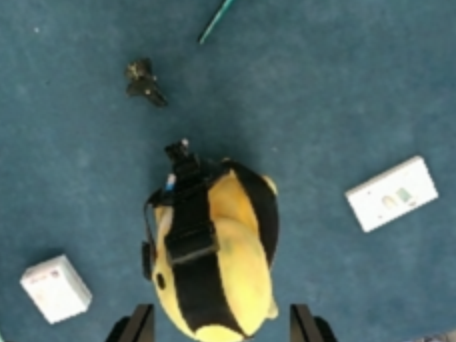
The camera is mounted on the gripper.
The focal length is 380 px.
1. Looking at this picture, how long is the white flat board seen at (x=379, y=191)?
Roughly 10.2 centimetres
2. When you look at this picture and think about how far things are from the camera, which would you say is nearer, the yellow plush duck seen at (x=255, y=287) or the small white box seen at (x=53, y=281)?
The yellow plush duck
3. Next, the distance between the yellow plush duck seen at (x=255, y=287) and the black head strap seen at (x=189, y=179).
Roughly 12.4 centimetres
